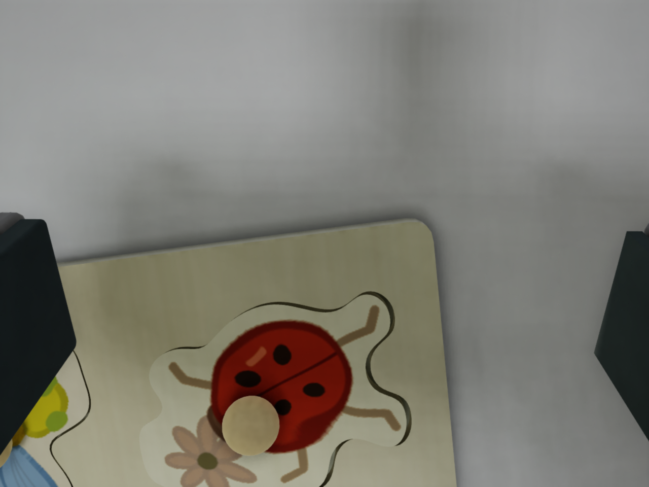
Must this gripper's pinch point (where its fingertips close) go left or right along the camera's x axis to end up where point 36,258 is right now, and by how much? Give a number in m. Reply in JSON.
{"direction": "left", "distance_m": 0.039}

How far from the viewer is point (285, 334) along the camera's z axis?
0.12m

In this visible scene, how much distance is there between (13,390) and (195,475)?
72 mm

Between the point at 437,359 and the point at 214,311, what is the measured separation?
5.1cm

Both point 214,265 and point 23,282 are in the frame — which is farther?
point 214,265

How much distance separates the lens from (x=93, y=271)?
12.4cm

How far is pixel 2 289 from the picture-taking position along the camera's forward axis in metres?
0.07

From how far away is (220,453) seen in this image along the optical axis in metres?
0.13

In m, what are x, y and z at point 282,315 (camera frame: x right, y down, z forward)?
(-0.009, 0.016, 0.124)

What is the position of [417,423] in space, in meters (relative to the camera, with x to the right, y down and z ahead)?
(0.021, 0.041, 0.128)

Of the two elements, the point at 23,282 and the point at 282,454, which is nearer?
the point at 23,282

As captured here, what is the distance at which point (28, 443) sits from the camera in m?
0.13

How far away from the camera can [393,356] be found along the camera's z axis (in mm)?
125

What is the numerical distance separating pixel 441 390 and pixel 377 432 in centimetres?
1.8

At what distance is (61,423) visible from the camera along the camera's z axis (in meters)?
0.13

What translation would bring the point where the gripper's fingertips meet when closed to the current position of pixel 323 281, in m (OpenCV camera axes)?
(-0.001, 0.002, 0.043)

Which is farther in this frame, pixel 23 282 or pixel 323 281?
pixel 323 281

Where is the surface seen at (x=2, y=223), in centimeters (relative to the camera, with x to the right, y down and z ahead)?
(-4.2, -0.3, 7.3)

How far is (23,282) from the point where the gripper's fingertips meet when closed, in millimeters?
40

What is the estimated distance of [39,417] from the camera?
13.0 cm

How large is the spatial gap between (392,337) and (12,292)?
7.9cm

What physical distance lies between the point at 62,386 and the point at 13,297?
0.07 meters

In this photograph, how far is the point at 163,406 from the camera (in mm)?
129
